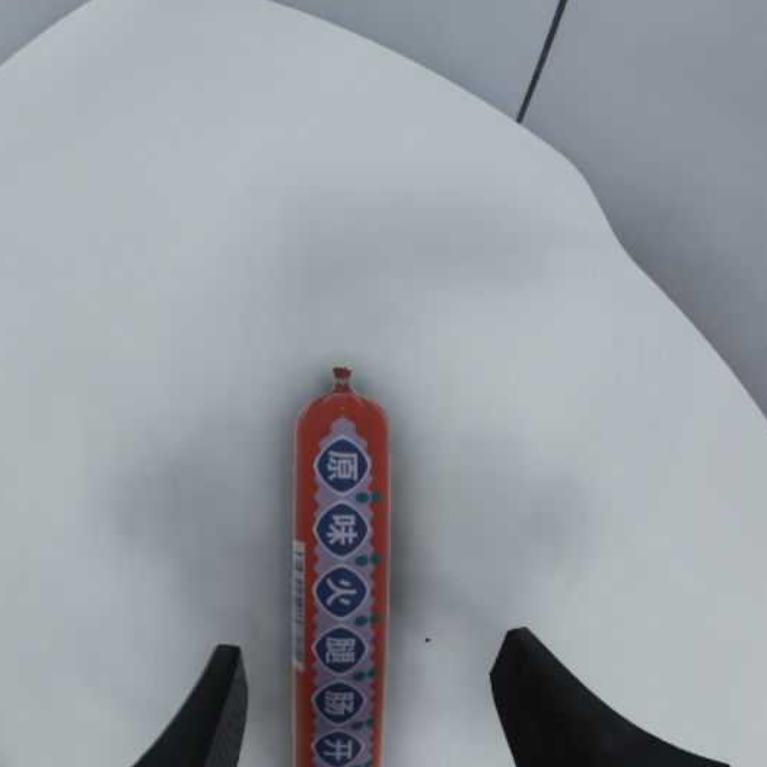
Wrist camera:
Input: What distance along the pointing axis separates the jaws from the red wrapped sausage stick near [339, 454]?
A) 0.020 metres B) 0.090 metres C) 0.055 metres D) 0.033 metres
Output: D)
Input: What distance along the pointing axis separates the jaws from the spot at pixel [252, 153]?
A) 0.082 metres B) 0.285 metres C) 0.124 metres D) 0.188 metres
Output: C)
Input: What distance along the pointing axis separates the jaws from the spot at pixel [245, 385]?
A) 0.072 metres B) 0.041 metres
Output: A)
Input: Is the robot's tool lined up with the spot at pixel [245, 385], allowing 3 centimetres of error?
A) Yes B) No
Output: B)
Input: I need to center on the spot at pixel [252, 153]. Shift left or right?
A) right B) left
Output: B)
